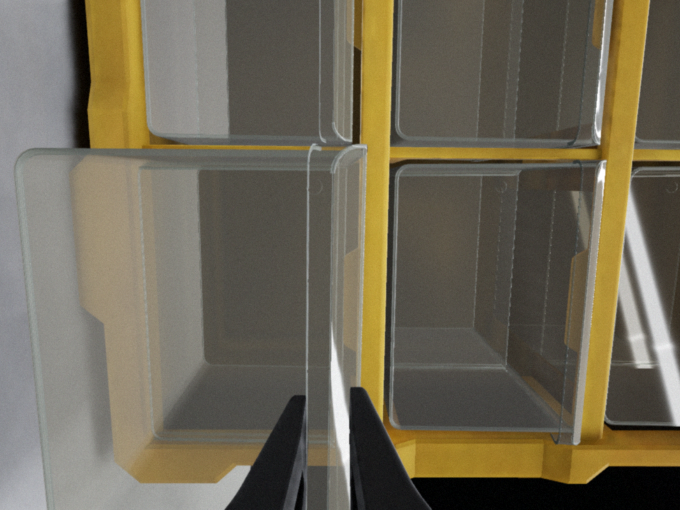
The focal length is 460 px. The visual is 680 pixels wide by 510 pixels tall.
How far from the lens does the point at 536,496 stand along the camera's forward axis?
4.544 feet

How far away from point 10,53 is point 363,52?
11.3 centimetres

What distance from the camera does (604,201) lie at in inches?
6.98

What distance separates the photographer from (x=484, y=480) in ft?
4.635

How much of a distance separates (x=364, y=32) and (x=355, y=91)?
150 millimetres

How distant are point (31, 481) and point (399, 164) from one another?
0.263 m

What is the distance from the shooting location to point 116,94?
0.541ft

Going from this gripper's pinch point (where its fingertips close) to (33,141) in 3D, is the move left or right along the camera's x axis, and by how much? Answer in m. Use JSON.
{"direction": "left", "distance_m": 0.097}

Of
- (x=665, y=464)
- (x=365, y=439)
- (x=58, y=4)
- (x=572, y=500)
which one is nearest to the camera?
(x=365, y=439)

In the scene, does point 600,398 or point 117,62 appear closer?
point 117,62

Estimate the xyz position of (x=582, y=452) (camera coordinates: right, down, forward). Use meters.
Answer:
(0.100, 0.081, 0.188)

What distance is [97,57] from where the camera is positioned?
16.4cm

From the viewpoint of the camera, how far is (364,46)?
6.58 inches

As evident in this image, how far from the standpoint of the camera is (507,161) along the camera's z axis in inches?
11.67

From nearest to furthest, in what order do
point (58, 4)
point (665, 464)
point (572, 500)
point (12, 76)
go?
point (12, 76) < point (58, 4) < point (665, 464) < point (572, 500)

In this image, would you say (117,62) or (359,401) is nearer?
(359,401)

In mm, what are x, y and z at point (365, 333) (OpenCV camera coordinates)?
(10, 32, 184)

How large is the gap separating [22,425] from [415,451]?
0.470 feet

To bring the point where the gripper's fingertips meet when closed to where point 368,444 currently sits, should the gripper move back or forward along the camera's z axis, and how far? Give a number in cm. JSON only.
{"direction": "back", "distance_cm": 2.7}

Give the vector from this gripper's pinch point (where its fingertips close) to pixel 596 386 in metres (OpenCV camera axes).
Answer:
(0.109, 0.019, 0.086)

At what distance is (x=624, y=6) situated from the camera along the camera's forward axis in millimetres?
166

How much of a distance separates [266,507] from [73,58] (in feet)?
0.579

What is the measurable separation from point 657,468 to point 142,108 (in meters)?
1.832

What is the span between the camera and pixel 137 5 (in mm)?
169

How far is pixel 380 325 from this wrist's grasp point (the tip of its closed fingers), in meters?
0.083

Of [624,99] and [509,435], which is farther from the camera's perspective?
[509,435]

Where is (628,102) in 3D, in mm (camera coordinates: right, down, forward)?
(108, -57, 172)
